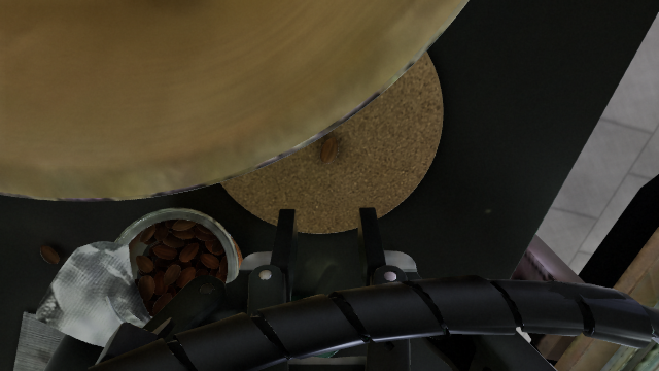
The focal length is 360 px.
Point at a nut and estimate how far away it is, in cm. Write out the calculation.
Pixel: (327, 147)
Endpoints: (323, 162), (335, 138)
Apparent size = sqrt((335 - 323)^2 + (162 - 138)^2) = 27 px
Real size ≈ 2.1 cm
Depth = focal length * real size / apparent size = 360 * 2.1 / 27 = 28.0 cm
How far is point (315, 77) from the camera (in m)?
0.122
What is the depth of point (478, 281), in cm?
7.5
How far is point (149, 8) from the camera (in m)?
0.196
